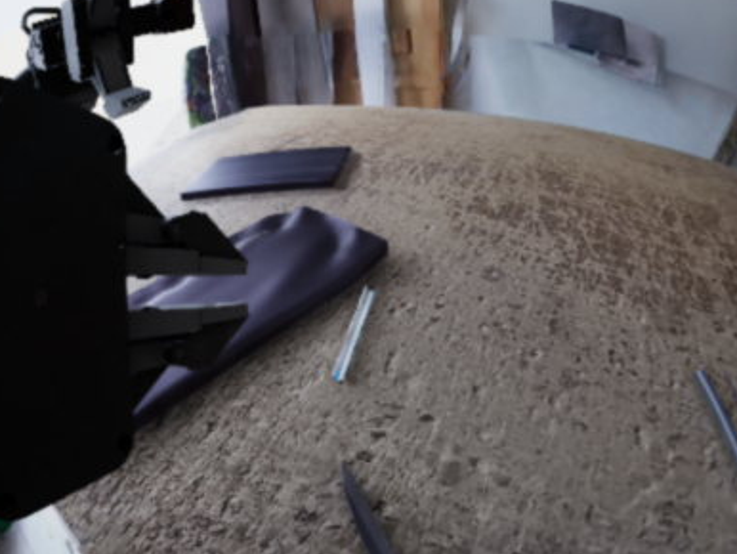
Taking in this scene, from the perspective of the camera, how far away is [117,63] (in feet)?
0.796

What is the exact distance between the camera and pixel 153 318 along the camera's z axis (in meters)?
0.101

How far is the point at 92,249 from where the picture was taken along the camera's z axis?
0.213 feet

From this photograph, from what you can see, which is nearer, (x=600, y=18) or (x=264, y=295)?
(x=264, y=295)

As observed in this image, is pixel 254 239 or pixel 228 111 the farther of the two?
pixel 228 111

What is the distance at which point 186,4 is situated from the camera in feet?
1.014

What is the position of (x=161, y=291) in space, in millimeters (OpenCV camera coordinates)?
(-270, 16, 447)

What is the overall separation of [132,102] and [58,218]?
0.825ft

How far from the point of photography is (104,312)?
0.068 meters

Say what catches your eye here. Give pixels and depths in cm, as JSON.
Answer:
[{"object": "staple strip", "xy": [369, 297], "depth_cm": 41.4}, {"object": "dark rectangular slab", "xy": [325, 159], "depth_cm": 69.7}]

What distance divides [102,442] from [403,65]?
1743 mm

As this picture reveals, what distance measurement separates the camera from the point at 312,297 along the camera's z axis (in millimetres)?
398

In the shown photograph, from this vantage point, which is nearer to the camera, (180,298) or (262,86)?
(180,298)

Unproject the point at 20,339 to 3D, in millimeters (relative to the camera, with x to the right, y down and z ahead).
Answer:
(-60, 10, 46)

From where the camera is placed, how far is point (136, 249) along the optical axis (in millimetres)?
95

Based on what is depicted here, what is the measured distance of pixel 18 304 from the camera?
0.151 ft

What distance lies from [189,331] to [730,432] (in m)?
0.406

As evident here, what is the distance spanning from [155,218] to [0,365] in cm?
7.6
